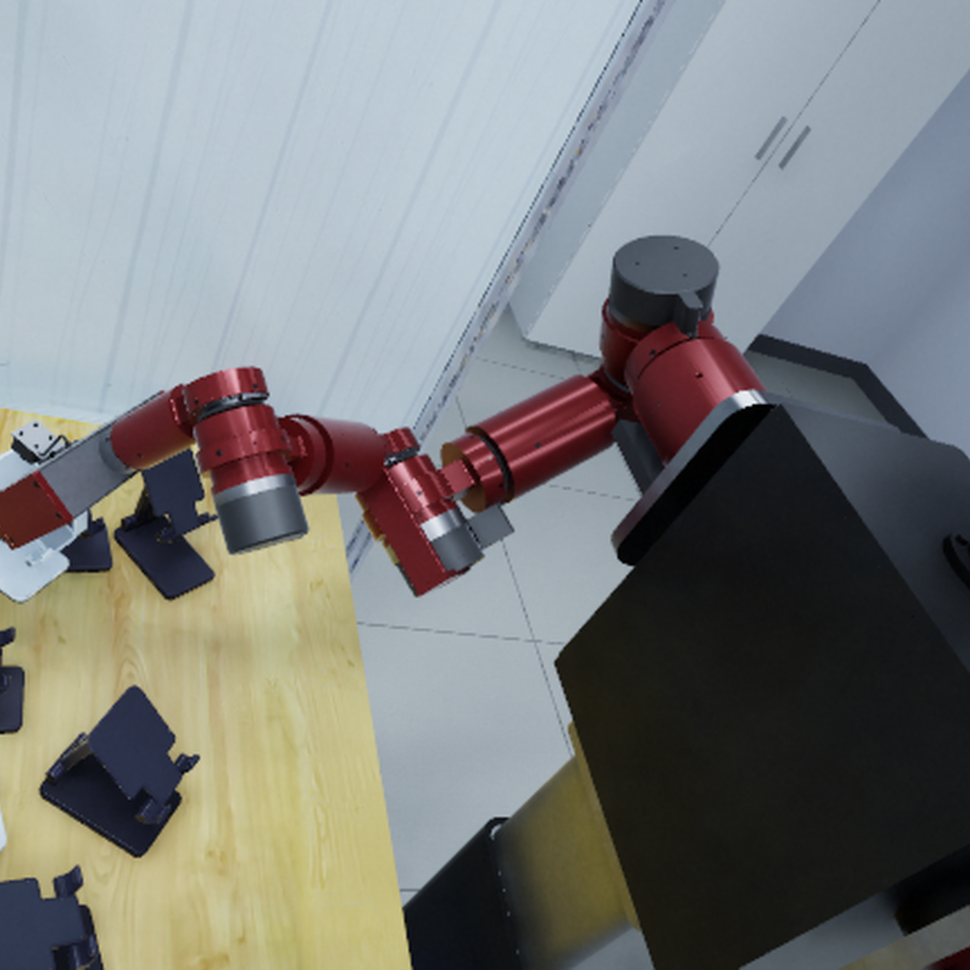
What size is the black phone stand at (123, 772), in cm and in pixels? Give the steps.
Real size ≈ 11.8 cm
Edge pixels: (87, 826), (161, 718)
Size in the image = √((161 - 87)² + (826 - 718)²) = 131 px
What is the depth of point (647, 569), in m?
0.70
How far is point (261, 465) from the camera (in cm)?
58.2
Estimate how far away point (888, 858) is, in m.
0.48
